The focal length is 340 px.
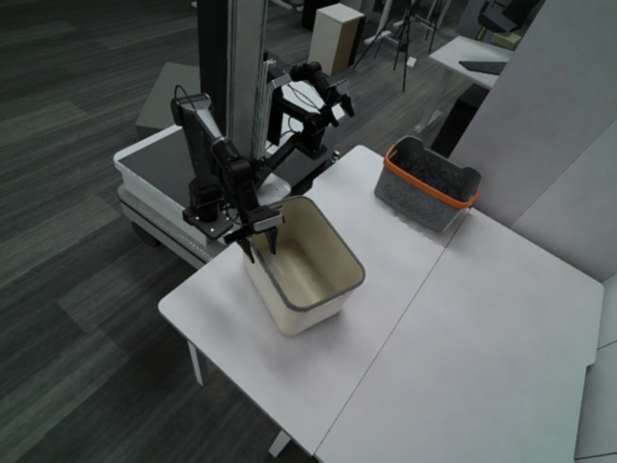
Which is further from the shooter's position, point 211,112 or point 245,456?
point 245,456

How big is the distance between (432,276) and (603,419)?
600 mm

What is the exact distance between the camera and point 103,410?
1.446 m

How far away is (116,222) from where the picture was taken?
204.5cm

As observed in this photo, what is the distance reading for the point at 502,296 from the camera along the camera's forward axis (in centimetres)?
125.4

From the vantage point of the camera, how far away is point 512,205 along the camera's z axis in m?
1.466

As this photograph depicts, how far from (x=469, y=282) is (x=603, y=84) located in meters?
0.755

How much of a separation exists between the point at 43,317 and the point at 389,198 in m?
1.705

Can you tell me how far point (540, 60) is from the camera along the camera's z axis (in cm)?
114.3

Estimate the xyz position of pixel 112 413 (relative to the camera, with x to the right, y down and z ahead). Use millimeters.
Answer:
(-827, 766, 1445)

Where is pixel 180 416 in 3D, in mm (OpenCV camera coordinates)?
(-552, 798, 1482)

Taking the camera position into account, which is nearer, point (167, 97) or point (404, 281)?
point (404, 281)

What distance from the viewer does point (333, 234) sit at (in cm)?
104.1

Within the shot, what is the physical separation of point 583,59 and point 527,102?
18.9cm

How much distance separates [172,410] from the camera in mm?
1490

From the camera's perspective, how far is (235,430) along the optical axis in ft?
4.869
